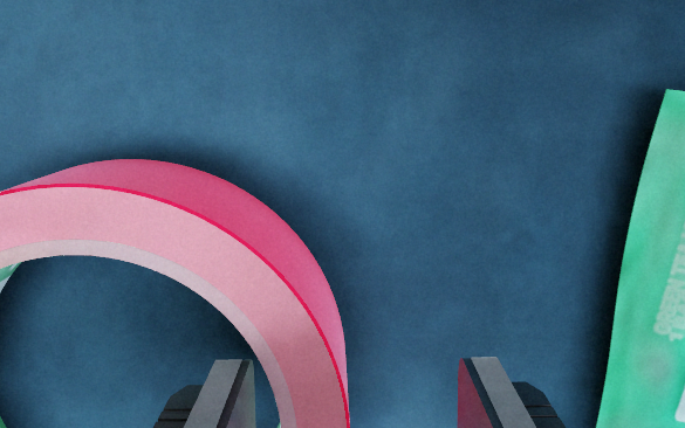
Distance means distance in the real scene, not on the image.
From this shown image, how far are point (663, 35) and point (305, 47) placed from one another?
8.3 cm

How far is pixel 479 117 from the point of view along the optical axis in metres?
0.19

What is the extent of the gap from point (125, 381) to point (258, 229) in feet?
0.21

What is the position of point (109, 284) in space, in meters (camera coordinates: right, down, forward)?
(-0.056, 0.017, 0.196)

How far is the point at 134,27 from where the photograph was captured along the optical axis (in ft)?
0.61

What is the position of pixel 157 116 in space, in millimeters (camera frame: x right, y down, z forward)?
(-43, -23, 189)

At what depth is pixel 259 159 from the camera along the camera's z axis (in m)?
0.19

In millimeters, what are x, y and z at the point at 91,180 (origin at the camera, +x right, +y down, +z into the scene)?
(-46, -6, 150)

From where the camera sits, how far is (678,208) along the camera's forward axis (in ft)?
0.62

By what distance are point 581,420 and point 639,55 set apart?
0.09m

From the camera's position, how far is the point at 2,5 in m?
0.18

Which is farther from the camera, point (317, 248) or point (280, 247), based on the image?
point (317, 248)

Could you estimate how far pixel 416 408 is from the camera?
20.3 centimetres

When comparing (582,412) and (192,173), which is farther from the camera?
(582,412)

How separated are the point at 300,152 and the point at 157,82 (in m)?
0.04

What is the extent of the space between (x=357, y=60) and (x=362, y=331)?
66 millimetres

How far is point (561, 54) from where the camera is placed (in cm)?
18.8

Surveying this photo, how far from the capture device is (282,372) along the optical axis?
15.1 centimetres

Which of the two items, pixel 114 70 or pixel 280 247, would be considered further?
pixel 114 70

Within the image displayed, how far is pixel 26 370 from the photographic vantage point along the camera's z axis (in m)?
0.20

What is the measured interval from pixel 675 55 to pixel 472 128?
0.05m
